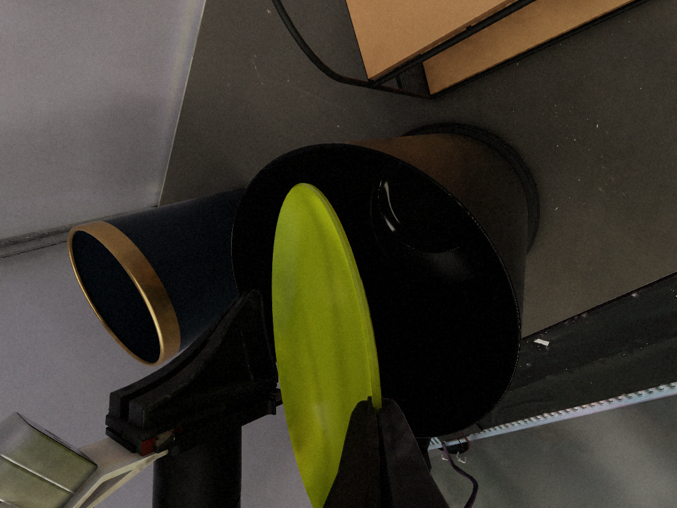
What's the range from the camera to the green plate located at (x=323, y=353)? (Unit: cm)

It's about 14.8 centimeters away.

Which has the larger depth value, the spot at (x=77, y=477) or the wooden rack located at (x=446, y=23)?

Farther: the wooden rack located at (x=446, y=23)

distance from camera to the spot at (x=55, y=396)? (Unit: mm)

532 millimeters from the camera.

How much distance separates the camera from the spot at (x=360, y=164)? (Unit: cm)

Around 33.2 centimeters.

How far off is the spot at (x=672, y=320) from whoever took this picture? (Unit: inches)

About 11.5 inches.

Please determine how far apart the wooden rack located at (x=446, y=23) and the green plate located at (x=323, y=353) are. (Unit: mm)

About 209 millimeters apart.

